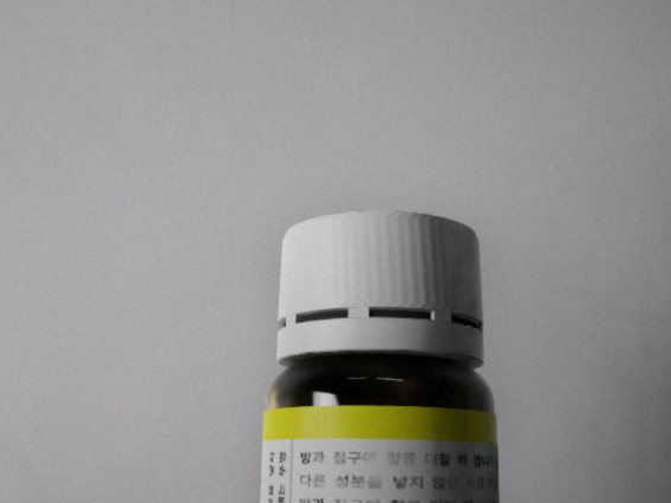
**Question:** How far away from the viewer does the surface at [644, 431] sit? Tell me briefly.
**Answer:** 0.129 meters.

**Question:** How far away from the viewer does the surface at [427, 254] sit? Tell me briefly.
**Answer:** 0.085 meters.

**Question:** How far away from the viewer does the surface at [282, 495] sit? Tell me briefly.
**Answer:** 0.081 meters.

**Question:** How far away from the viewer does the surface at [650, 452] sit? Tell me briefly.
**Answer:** 0.128 meters.

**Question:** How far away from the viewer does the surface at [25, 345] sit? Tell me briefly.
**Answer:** 0.136 meters.

